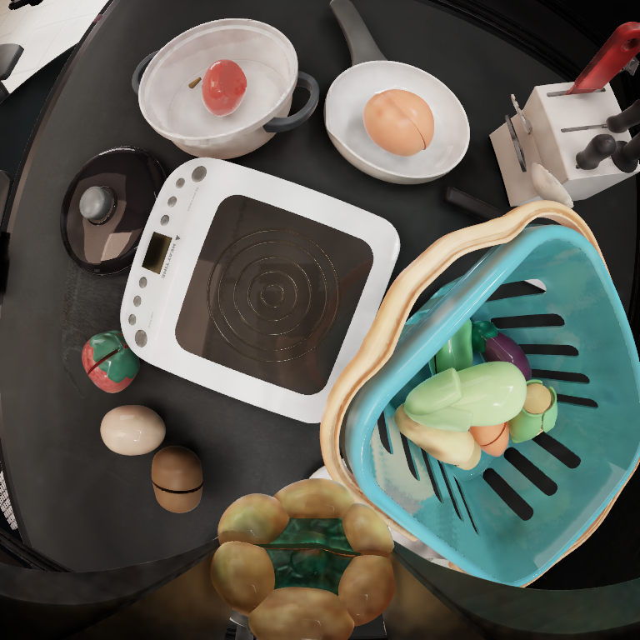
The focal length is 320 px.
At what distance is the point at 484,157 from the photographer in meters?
0.243

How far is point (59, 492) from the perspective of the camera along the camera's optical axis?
0.244m

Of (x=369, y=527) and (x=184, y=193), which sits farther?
(x=184, y=193)

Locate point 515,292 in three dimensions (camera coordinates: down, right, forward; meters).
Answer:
(-0.025, 0.182, 0.258)

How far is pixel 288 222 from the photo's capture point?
0.202 metres

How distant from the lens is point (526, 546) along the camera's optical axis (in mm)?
175

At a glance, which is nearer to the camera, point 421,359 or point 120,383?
point 421,359

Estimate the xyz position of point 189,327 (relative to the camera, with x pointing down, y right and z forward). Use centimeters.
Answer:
(0.5, -8.9, 20.4)

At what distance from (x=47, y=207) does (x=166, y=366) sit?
209 mm

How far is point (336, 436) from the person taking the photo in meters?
0.127

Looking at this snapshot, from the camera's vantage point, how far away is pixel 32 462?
0.238m

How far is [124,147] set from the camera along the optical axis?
206 mm

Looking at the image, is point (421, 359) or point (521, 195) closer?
point (421, 359)

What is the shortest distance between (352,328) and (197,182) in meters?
0.148

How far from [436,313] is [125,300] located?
0.694 feet

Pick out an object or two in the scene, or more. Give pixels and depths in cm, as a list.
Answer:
- brown toy vegetable (185,467): 21.4 cm
- teal basket (434,524): 14.2 cm
- toy strawberry (121,366): 20.0 cm

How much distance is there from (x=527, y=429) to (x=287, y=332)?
209mm

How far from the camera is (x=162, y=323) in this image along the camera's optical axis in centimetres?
20.3
